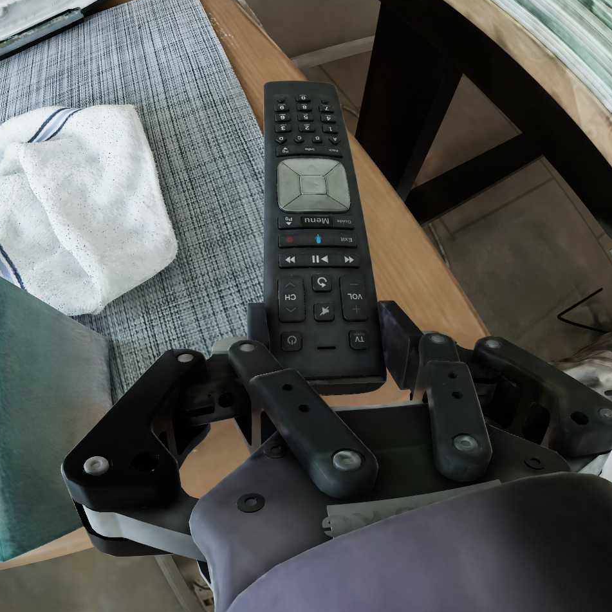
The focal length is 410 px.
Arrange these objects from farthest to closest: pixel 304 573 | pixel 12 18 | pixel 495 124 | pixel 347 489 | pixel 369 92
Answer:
pixel 495 124
pixel 369 92
pixel 12 18
pixel 347 489
pixel 304 573

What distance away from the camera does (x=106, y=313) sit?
0.834ft

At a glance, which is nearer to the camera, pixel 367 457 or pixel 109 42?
pixel 367 457

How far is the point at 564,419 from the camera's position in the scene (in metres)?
0.088

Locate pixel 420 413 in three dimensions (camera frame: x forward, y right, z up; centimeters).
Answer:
(9.9, 2.9, -2.7)

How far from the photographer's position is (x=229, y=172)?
0.288 metres

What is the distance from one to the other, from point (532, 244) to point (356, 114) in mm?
610

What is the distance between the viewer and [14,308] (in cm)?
14.0

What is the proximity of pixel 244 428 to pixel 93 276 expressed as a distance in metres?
0.153

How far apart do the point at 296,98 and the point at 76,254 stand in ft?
0.536

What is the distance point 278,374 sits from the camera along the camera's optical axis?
10.1 centimetres

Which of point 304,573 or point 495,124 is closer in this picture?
point 304,573

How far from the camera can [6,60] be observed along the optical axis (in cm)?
32.8

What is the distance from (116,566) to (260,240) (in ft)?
1.977

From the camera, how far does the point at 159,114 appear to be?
0.305 m

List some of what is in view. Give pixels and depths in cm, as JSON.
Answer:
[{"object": "white towel", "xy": [80, 181], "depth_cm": 24.9}, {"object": "black remote", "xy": [316, 205], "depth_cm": 18.5}]

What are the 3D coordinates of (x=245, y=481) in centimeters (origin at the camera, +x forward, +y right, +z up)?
(7.4, -1.1, -3.4)

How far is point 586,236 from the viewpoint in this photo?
3.314 feet
